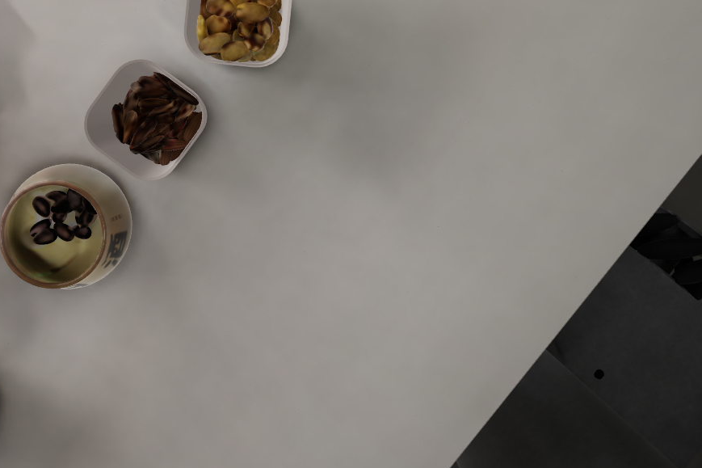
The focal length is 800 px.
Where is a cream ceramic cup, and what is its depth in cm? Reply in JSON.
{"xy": [44, 263], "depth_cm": 52.8}
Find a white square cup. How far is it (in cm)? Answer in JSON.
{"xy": [94, 132], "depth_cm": 49.1}
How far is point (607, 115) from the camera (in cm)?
54.5
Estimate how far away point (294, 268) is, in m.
0.54
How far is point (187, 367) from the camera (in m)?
0.54
